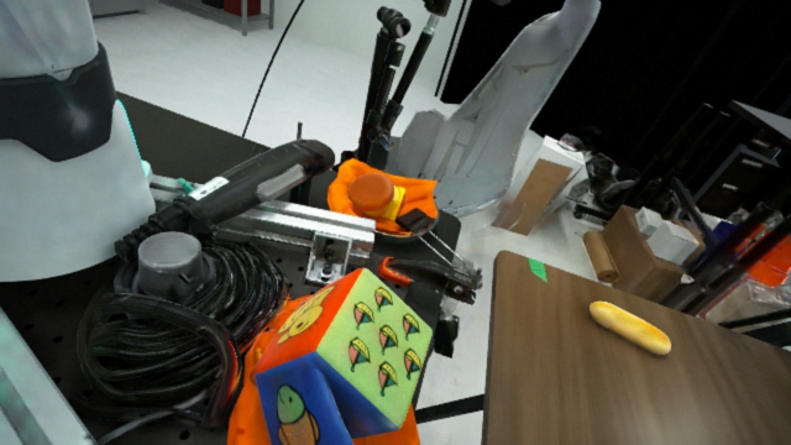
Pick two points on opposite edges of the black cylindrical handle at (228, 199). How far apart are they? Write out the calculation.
Actual size ≈ 23.7 cm
Edges: (114, 244), (334, 159)
Size in pixels = √((334 - 114)² + (244 - 159)²) = 236 px
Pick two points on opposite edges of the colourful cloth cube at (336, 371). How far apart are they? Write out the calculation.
Actual size ≈ 10.6 cm
Edges: (284, 323), (399, 428)
Size in pixels = √((399 - 284)² + (428 - 323)²) = 156 px
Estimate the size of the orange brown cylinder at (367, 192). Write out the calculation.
Actual size ≈ 5.8 cm
Edges: (348, 192), (394, 192)
Size in pixels = 394 - 348 = 46 px
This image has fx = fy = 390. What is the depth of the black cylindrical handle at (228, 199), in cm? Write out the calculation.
Depth = focal length · actual size / size in pixels = 390 · 23.7 / 236 = 39.2 cm
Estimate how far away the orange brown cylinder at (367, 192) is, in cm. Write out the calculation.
Depth = focal length · actual size / size in pixels = 390 · 5.8 / 46 = 49.2 cm
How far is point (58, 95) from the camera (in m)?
0.232
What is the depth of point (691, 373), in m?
0.476
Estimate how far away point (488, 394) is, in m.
0.389
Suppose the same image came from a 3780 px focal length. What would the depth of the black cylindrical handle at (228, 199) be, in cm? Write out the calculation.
Depth = focal length · actual size / size in pixels = 3780 · 23.7 / 236 = 379.6 cm
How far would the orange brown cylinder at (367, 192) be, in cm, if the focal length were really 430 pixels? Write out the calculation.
Depth = focal length · actual size / size in pixels = 430 · 5.8 / 46 = 54.2 cm
